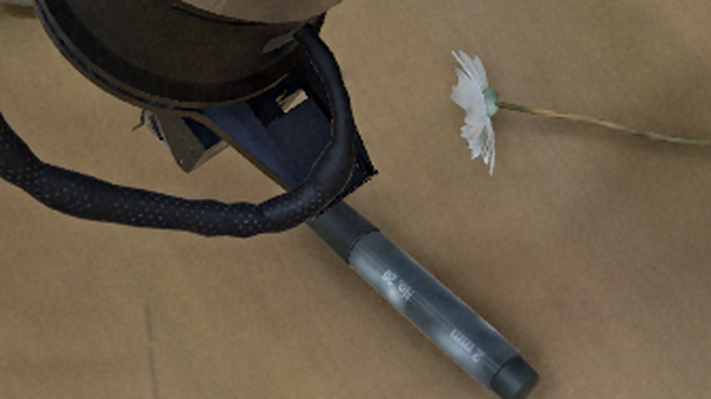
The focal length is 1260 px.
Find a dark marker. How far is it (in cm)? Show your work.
Pixel: (383, 262)
Endpoints: (356, 242), (532, 396)
Size in pixels = sqrt((532 - 356)^2 + (396 - 242)^2) = 234 px
Physical size: about 10.1 cm
Depth = focal length * physical size / size in pixels = 1260 * 10.1 / 234 = 54.4 cm
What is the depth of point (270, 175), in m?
0.343
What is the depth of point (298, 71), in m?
0.353
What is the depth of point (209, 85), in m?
0.325
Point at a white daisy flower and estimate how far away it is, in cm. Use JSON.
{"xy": [480, 100], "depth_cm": 57.6}
